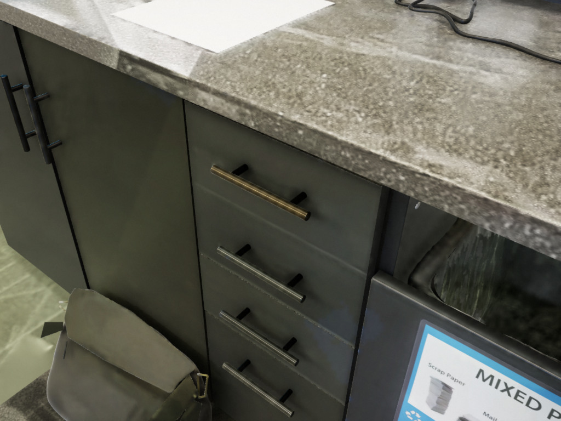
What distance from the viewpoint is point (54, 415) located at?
1239 millimetres

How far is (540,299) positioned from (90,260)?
3.045ft

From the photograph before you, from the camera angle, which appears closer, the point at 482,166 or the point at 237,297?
the point at 482,166

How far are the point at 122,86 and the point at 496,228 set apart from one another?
56.3 cm

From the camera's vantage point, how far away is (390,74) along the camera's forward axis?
2.262ft

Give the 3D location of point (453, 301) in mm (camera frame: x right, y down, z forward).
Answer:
(266, 140, 832)

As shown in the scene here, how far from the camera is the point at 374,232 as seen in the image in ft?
2.026

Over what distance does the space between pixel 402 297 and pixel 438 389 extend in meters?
0.137

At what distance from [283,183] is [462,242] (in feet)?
0.904

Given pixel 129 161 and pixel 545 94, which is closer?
pixel 545 94

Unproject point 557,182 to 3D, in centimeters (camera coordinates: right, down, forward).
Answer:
(26.1, -2.7, 50.9)

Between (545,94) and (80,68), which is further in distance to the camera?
(80,68)

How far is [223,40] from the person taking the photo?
76.0cm

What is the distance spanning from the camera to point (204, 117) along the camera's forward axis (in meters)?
0.712

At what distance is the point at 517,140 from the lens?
1.863 feet

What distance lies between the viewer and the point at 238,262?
76.3 centimetres

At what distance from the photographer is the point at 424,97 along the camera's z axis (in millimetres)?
641
